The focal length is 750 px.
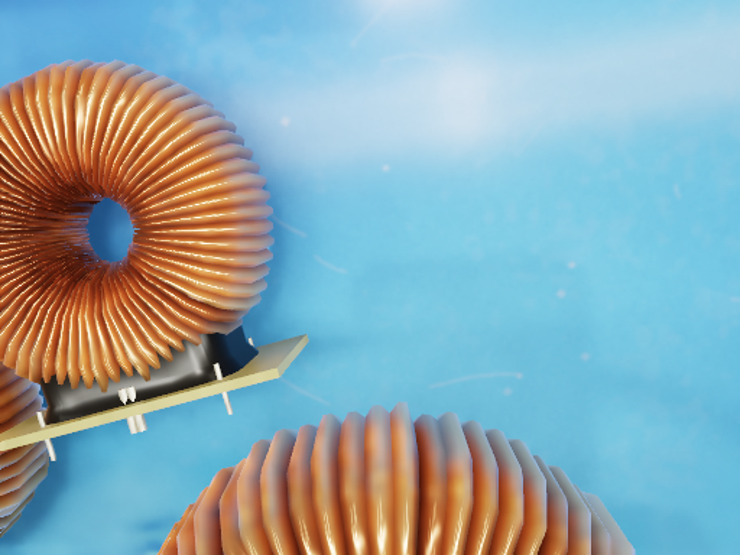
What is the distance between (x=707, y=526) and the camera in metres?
0.145

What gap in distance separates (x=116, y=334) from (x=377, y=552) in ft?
0.226

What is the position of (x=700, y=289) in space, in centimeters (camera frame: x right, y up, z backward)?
(6.1, -0.2, -13.8)

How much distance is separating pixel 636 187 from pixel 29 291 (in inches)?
4.14

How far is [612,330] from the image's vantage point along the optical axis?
0.460ft

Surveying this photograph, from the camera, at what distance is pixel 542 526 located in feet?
0.215

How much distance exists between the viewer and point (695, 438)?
143 mm

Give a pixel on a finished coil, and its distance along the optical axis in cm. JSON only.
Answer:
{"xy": [65, 304], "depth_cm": 11.8}

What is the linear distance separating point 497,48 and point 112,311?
0.080 meters

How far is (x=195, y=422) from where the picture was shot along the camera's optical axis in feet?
0.483

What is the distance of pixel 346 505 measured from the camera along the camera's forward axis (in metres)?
0.065

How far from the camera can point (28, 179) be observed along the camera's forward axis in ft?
0.384

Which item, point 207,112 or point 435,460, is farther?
point 207,112

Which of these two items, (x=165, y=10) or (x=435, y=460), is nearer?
(x=435, y=460)

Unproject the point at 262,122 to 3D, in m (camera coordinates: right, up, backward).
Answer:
(-0.020, 0.029, -0.138)

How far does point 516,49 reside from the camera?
134 mm

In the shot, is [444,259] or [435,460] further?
[444,259]

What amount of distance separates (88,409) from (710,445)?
0.368 feet
